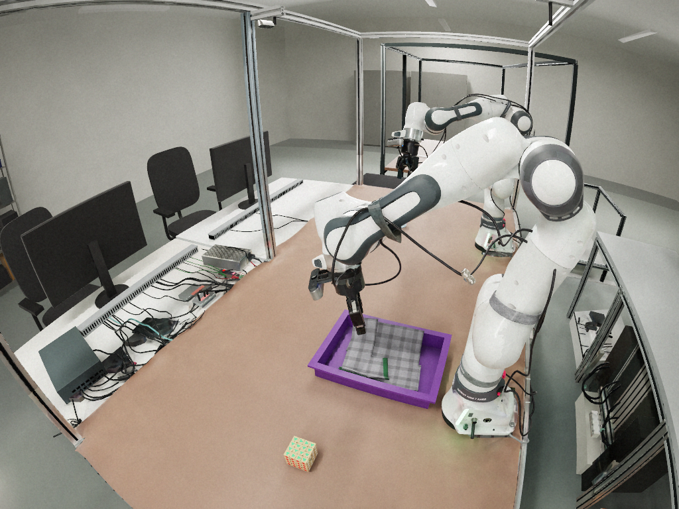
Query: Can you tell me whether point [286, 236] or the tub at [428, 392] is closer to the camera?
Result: The tub at [428, 392]
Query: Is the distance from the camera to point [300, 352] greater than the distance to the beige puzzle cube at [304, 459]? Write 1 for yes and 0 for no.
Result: 1
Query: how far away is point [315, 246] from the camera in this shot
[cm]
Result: About 169.1 centimeters
